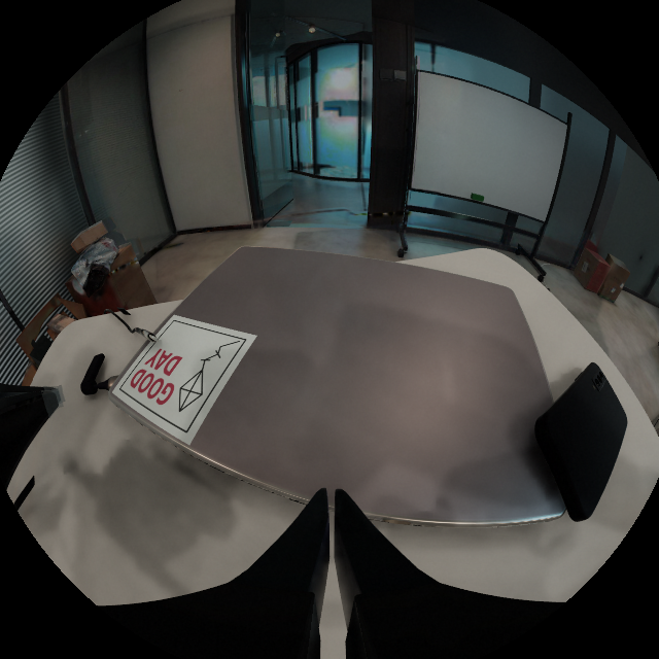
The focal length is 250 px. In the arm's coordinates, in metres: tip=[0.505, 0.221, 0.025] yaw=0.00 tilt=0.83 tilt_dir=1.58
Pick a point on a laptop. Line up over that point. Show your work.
Laptop: at (348, 355)
Where the gripper would land: (331, 512)
Gap right in the picture ≈ 0.012 m
Gap up in the picture ≈ 0.094 m
Picture right, in the arm's axes = (cos(yaw), sin(yaw)) = (cos(0.00), sin(0.00)) = (1.000, 0.000)
Picture up, in the arm's axes = (-sin(yaw), cos(yaw)) = (0.000, 1.000)
Move = gap right · picture right + gap up · picture up = 0.012 · (1.000, 0.000) + 0.094 · (0.000, 1.000) = (0.012, 0.094) m
Target = tip + move = (0.505, 0.221) + (0.012, 0.094) = (0.517, 0.315) m
Distance to move = √(0.012² + 0.094²) = 0.095 m
Lined up to begin with (within 0.02 m)? 0.095 ≥ 0.02, so no
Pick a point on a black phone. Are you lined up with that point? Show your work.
Black phone: at (575, 449)
Where the gripper would land: (331, 512)
Gap right in the picture ≈ 0.147 m
Gap up in the picture ≈ 0.001 m
Picture right, in the arm's axes = (cos(yaw), sin(yaw)) = (cos(0.00), sin(0.00)) = (1.000, 0.000)
Picture up, in the arm's axes = (-sin(yaw), cos(yaw)) = (0.000, 1.000)
Move = gap right · picture right + gap up · picture up = 0.147 · (1.000, 0.000) + 0.001 · (0.000, 1.000) = (0.147, 0.001) m
Target = tip + move = (0.505, 0.221) + (0.147, 0.001) = (0.652, 0.222) m
Distance to move = √(0.147² + 0.001²) = 0.147 m
Lined up (within 0.02 m)? 0.147 ≥ 0.02, so no
